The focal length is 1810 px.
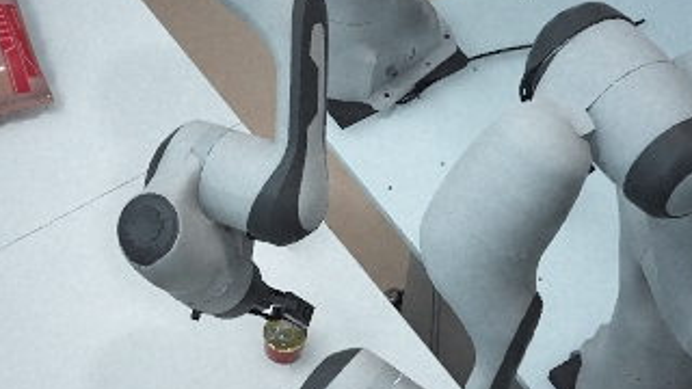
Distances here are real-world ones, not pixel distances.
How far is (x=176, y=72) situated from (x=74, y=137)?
0.169 m

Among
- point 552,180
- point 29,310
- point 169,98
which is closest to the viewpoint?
point 552,180

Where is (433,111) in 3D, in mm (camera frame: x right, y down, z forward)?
(116, -111, 2408)

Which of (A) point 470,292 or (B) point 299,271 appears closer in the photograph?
(A) point 470,292

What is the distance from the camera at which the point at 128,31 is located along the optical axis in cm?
245.4

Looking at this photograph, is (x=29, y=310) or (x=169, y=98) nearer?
(x=29, y=310)

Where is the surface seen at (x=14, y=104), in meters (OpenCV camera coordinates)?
(-0.430, -0.116, 2.343)

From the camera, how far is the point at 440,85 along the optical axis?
2.434 meters

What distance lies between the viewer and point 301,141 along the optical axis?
1.777 m

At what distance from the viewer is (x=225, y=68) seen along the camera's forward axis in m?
3.404

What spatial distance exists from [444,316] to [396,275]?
0.453 metres

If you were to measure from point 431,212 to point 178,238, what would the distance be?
0.963 feet

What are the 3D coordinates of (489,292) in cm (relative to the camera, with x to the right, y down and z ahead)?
(12.6, 8.6, 159.0)

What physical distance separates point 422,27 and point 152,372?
1.933 ft

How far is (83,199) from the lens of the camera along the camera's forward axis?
2291mm

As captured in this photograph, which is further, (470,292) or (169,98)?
(169,98)

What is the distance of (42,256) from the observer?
2239 millimetres

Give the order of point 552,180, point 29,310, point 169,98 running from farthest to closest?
point 169,98, point 29,310, point 552,180

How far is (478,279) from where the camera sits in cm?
158.3

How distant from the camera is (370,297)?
2227 mm

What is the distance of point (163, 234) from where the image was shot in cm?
176.6

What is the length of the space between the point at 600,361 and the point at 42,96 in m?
0.808

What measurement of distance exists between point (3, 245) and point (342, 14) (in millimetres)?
512
